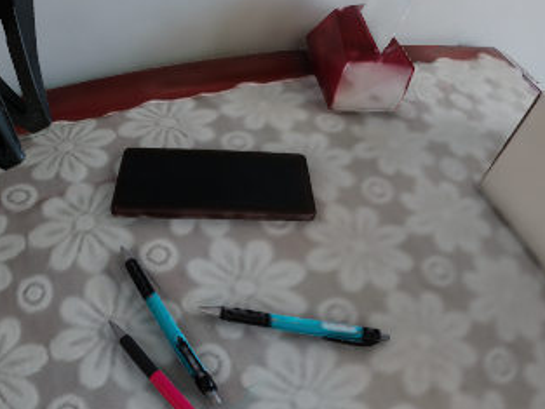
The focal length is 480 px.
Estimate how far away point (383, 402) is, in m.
0.318
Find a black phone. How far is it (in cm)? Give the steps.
Position in the image: (234, 197)
Edge pixels: (117, 182), (311, 186)
Size in the image = √((311 - 117)² + (186 - 182)²) = 194 px
Physical size ≈ 16.7 cm
Distance = focal length × physical size / size in the image = 480 × 16.7 / 194 = 41.3 cm
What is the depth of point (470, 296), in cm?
38.5
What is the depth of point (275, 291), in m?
0.355
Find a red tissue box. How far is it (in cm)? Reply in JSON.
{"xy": [376, 80], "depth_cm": 46.6}
